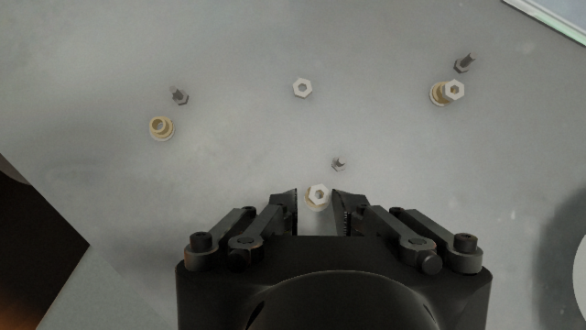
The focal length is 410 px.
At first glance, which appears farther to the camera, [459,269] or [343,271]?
[459,269]

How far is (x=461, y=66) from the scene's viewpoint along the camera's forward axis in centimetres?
25.8

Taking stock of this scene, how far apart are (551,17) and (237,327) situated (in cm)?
27.6

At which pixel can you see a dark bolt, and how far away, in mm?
[465,61], 251 mm

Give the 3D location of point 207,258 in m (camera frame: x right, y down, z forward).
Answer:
(-0.024, 0.027, 0.116)

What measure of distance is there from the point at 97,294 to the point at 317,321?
0.760 m

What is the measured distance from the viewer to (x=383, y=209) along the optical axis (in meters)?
0.153

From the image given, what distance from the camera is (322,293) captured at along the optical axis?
84 millimetres

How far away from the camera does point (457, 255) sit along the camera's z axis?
0.116 metres

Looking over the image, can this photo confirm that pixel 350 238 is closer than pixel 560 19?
Yes

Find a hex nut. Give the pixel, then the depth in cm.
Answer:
(307, 83), 25.7 cm

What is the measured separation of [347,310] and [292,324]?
1.1 cm

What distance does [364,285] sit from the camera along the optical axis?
87 millimetres

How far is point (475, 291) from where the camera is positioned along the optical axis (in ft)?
0.362

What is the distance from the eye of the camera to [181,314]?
11.8 centimetres

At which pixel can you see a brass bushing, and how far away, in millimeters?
[153,126], 250 millimeters

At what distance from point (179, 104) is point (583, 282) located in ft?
0.864

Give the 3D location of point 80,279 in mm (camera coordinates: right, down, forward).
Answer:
(-376, 201, 724)

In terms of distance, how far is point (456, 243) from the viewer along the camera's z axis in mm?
118

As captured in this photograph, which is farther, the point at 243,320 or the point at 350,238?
the point at 350,238
